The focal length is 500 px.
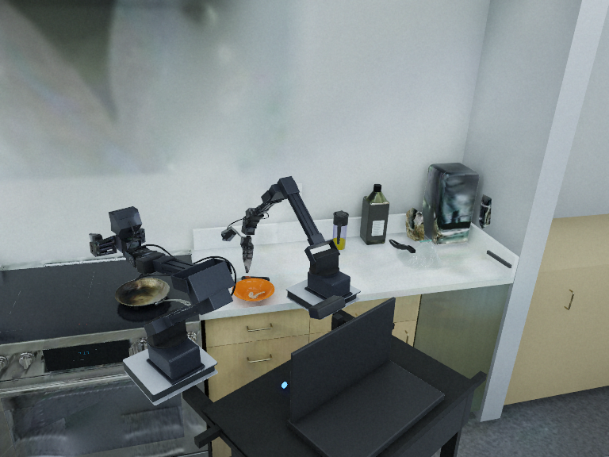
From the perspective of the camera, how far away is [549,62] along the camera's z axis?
1.957 m

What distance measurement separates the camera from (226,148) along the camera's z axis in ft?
7.354

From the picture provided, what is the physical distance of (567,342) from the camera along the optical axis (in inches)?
100.98

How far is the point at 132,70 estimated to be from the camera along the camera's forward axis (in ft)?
6.596

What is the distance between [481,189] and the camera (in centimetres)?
244.6

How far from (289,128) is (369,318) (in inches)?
49.23

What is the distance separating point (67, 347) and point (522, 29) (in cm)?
217.0

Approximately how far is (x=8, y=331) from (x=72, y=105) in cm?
89.5

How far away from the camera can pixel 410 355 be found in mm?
1444

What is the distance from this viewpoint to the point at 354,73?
7.388 feet

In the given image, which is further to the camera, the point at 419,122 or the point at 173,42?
the point at 419,122

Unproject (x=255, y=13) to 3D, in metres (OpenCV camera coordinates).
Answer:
(-0.199, -0.876, 2.043)

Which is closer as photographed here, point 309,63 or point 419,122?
point 309,63

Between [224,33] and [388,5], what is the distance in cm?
72.0

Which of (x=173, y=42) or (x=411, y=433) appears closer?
(x=411, y=433)

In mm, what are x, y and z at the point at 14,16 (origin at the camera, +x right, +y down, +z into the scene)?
(-1063, -778, 1835)

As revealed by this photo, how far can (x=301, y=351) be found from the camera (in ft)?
3.623

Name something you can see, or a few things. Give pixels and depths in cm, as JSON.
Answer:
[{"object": "orange bowl", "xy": [242, 292], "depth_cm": 203.3}, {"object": "pan", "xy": [132, 297], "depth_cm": 198.3}, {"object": "wooden drawer", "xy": [280, 323], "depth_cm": 204.8}, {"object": "dark bottle", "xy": [377, 203], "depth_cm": 240.4}]
